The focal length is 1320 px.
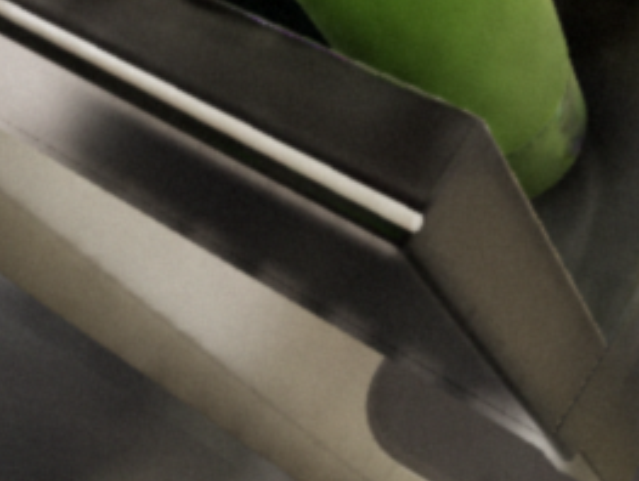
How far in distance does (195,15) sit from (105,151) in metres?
0.075

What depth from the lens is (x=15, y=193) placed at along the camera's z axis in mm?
697

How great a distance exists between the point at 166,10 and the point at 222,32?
0.52 inches

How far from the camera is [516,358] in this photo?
0.774ft

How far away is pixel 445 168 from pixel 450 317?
3.0cm

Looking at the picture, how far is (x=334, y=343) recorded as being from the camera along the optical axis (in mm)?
987

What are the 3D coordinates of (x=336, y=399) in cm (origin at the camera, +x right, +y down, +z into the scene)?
(1.3, 12.3, 102.1)

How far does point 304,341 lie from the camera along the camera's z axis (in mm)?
956

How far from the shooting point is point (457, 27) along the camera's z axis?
0.788 ft

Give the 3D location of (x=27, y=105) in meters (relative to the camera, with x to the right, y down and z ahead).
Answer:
(-0.066, -0.030, 0.308)

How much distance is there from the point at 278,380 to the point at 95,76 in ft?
2.396

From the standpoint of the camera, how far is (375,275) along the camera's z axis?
0.223 meters

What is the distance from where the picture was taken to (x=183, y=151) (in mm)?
233

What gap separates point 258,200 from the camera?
9.02 inches

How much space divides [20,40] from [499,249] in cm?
9.4

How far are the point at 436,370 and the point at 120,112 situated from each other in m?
0.086

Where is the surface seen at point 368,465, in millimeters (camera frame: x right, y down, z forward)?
(41, 188, 1102)

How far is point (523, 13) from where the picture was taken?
0.243 metres
